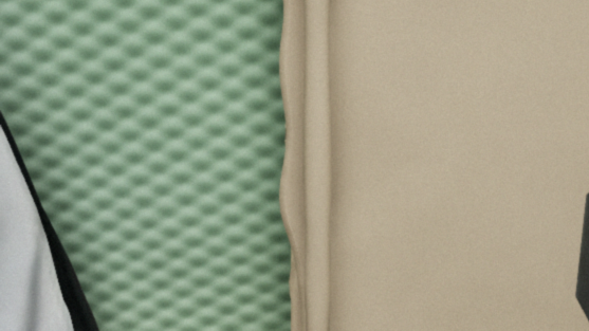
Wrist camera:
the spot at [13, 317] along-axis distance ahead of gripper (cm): 5.8
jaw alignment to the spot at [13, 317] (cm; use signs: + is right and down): [-7.1, 5.9]
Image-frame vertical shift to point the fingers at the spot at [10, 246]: down
